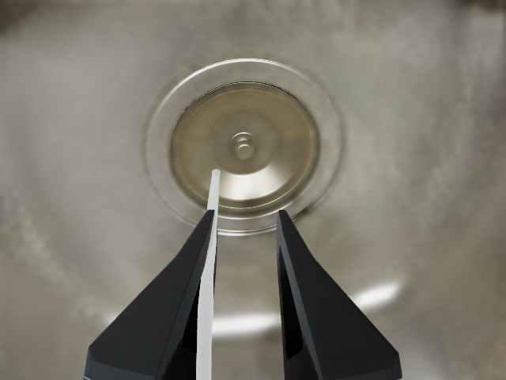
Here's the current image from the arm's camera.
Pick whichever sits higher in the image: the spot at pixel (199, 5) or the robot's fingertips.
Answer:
the spot at pixel (199, 5)
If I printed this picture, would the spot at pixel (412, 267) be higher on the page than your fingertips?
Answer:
no
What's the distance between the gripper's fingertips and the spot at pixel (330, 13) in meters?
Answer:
about 0.101 meters
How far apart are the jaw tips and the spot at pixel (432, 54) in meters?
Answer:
about 0.131 meters
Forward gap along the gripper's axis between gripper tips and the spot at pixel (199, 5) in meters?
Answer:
about 0.039 meters
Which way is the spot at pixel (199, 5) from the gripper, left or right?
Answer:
left
